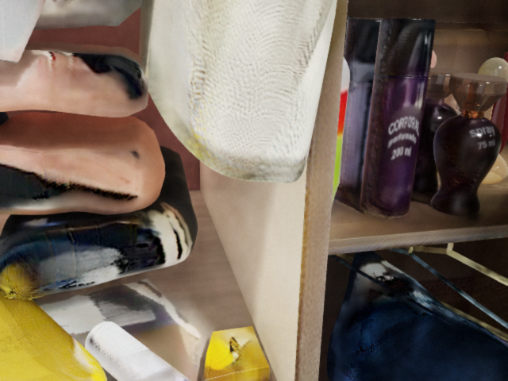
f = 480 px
What is the length of the purple spray bottle seen at (x=384, y=182) at its widest or tallest, whichever is longer? -> 13.6 centimeters.
Estimate the real-world distance between the yellow hanger seen at (x=447, y=252) and the dark bottle seen at (x=459, y=176). -> 17.2 centimeters.
Determine whether the purple spray bottle seen at (x=384, y=182) is narrower than 1.9 centimeters. Write 1 for yes and 0 for no. -> 0
How much distance separates the camera from the yellow hanger seen at (x=447, y=252)? -> 61.6 centimeters.
